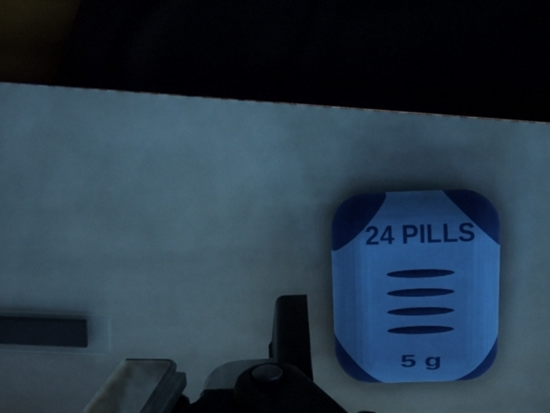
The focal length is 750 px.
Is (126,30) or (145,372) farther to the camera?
(126,30)

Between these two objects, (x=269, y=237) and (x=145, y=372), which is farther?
(x=269, y=237)

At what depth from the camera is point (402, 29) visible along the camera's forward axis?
0.20 m

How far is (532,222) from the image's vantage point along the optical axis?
0.20m

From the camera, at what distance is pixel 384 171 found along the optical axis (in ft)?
0.66

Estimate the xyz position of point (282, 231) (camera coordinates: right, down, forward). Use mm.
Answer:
(2, 7, 208)

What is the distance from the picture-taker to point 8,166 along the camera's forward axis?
0.21 metres

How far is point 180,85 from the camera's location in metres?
0.21

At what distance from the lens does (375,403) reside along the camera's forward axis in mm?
219

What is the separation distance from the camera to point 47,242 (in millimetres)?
212

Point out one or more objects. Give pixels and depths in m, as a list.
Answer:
- light blue box [411,246]: 0.185 m

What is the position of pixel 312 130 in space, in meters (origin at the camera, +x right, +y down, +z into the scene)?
(0.010, -0.020, 0.200)

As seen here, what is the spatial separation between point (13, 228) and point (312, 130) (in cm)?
8.8

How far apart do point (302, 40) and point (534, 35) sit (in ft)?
0.20

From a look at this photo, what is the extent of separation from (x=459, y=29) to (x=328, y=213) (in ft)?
0.20

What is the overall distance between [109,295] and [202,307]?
0.03 meters

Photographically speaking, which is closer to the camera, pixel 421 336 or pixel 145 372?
pixel 145 372

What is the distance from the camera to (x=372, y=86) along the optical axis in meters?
0.20
